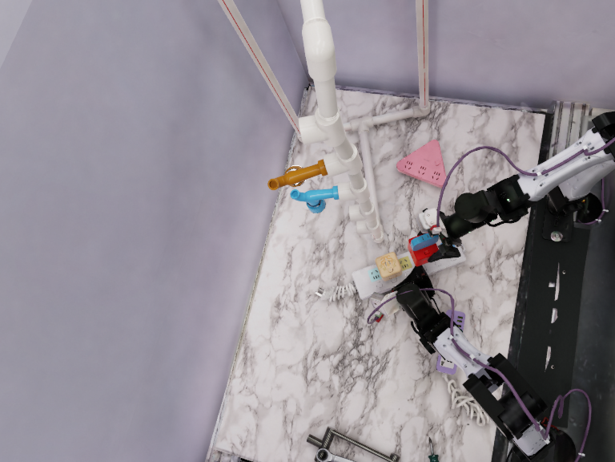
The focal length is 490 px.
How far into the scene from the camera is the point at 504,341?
4.015ft

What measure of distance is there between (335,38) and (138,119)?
2.365 feet

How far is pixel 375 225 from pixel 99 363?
660 mm

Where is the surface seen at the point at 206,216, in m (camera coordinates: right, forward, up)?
(-0.227, 1.107, 0.032)

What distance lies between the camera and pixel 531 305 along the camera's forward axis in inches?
48.35

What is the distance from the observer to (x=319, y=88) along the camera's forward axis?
586mm

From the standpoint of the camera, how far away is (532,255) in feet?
4.14

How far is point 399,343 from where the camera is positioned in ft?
4.21

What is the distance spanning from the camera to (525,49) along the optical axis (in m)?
1.19

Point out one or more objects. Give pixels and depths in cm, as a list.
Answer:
- pink triangular socket (427, 171): 135.8 cm
- purple power strip (450, 368): 120.8 cm
- beige cube plug (391, 266): 125.4 cm

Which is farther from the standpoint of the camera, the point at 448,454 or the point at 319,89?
the point at 448,454

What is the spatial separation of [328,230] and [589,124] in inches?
31.01

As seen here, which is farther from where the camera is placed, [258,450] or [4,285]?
[258,450]

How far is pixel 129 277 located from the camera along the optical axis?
0.89 meters

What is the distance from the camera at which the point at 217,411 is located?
4.422 ft

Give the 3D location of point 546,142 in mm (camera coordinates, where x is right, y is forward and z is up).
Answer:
(679, 1348, 251)

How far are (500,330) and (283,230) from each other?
0.66 m

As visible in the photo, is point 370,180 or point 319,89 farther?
point 370,180
